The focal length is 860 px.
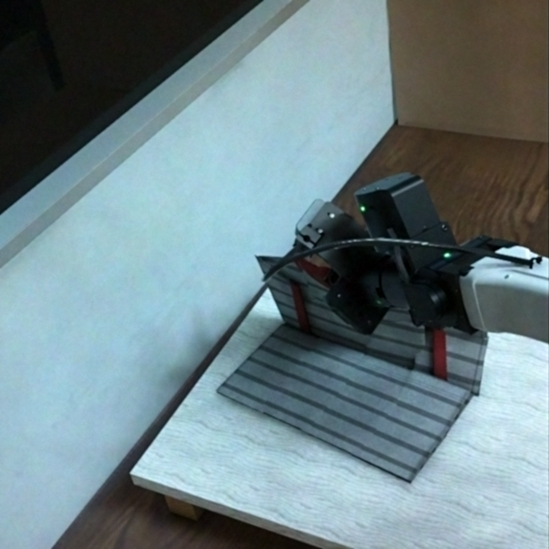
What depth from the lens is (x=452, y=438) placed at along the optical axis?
96.6 cm

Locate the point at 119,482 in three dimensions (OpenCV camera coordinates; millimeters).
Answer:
(-198, 266, 1103)

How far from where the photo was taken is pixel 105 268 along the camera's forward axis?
1028mm

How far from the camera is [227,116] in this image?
119.8cm

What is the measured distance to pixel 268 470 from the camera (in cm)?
96.9

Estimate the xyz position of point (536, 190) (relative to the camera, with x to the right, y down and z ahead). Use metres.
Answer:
(0.448, -0.143, 1.475)

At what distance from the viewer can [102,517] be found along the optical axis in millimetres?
1063

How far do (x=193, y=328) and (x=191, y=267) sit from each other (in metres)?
0.09

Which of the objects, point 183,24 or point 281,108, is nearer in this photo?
point 183,24

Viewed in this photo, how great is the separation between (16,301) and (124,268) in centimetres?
17.8

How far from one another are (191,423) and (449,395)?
1.016ft

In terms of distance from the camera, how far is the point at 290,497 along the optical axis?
0.94 metres

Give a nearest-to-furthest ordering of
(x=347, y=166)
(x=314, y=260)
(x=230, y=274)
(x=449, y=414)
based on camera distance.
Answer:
(x=449, y=414) → (x=230, y=274) → (x=314, y=260) → (x=347, y=166)

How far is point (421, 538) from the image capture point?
87.1 centimetres

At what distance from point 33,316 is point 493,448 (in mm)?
523

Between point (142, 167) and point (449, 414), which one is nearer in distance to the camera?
point (449, 414)

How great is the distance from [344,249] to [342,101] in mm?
699

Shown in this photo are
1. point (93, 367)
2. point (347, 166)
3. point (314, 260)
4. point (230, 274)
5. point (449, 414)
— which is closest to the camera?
point (449, 414)

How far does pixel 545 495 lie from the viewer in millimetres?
889

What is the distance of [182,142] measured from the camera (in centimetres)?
111.6

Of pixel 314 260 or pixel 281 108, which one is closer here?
pixel 281 108

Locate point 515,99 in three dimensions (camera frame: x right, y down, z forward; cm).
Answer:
(43.9, -31.8, 156.9)

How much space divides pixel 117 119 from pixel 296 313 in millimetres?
331
